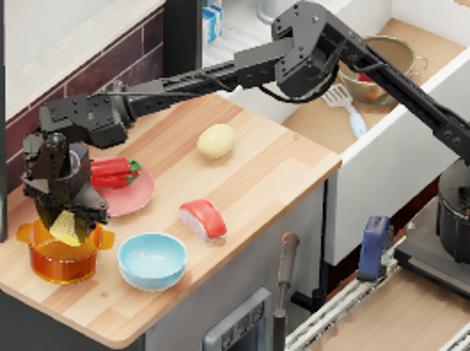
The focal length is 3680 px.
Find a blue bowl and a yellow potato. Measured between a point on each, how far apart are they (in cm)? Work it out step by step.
Blue bowl: pixel (153, 250), depth: about 387.6 cm
Yellow potato: pixel (215, 144), depth: about 399.0 cm
Offset across the image: about 12.5 cm
Depth offset = 399.0 - 387.6 = 11.4 cm
Straight-line distance = sqrt(offset across the image^2 + depth offset^2) = sqrt(12.5^2 + 11.4^2) = 16.9 cm
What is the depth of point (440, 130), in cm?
376.0
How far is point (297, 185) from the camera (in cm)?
398.5
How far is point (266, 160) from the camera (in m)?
4.015
